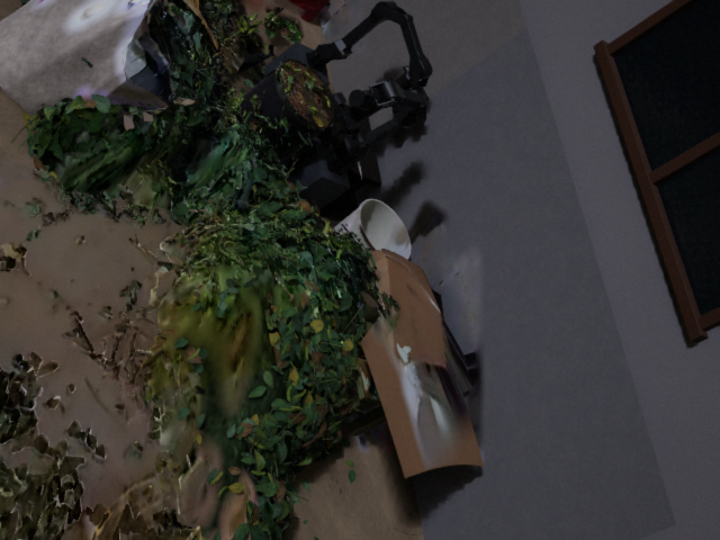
What's the depth to point (675, 118)? Tell me briefly. Depth: 12.8 feet.
From this vantage point, how far off is the green foliage at (183, 64)? Tell me briefly. Around 12.9 feet.
I'd like to know the distance between the brown board at (442, 437) and the green foliage at (183, 64). Tell me briefly. Close to 4.6 feet.
Please determine how far apart point (105, 207) and point (315, 343) are. Tell me briefly. 2.5 feet or so.
How far into the scene is point (315, 343), counting from the camera? Tell me briefly. Maybe 12.2 feet.
Please give distance of point (675, 118) from point (200, 275). Tell me briefly. Straight line: 5.0 feet.
